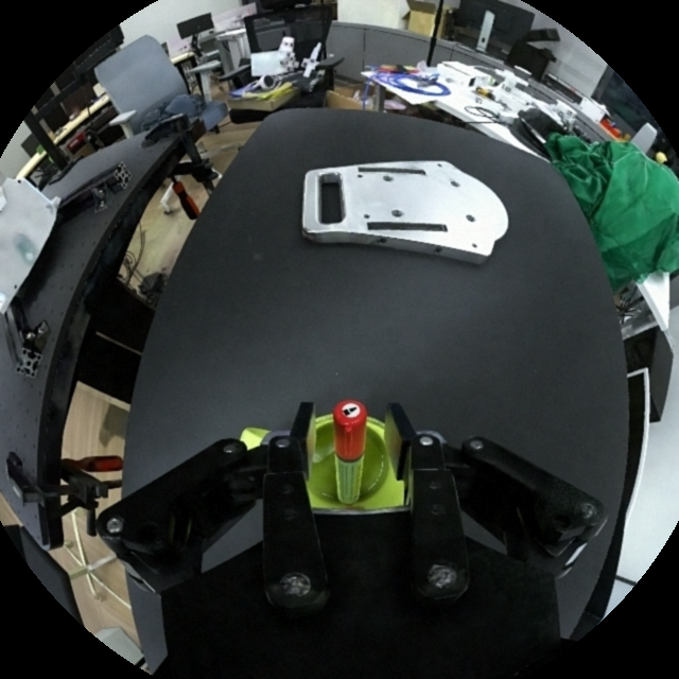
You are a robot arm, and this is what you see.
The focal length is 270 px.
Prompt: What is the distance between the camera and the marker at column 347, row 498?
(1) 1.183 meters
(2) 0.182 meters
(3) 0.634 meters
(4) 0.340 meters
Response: (2) 0.182 meters

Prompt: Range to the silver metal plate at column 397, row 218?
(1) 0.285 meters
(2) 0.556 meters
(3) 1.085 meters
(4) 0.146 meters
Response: (1) 0.285 meters

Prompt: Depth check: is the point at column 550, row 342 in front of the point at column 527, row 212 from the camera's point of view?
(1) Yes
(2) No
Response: (1) Yes

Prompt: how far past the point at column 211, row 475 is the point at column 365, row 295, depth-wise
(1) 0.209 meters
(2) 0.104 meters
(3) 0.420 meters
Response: (1) 0.209 meters

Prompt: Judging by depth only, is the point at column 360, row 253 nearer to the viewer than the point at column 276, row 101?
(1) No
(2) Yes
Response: (2) Yes

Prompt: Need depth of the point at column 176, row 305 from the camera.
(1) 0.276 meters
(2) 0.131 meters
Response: (1) 0.276 meters

